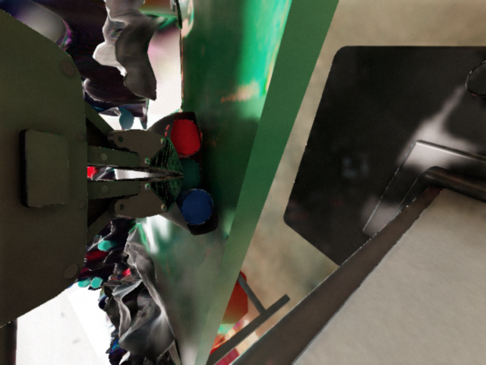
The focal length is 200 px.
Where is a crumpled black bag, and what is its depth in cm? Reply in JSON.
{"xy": [155, 330], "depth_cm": 51.8}
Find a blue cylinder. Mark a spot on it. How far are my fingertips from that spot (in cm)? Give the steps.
Where the fingertips would meet: at (178, 175), depth: about 20.0 cm
Blue cylinder: at (190, 210), depth: about 19.5 cm
Forward = object depth - fingertip depth = 19.5 - 20.0 = -0.5 cm
Right of the fingertips: about 1.3 cm
Down from the fingertips: about 3.5 cm
Distance = sqrt(forward^2 + right^2 + down^2) = sqrt((-0.5)^2 + 1.3^2 + 3.5^2) = 3.8 cm
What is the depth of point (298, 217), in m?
0.703
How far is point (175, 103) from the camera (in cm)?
22.8
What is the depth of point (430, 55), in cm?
37.9
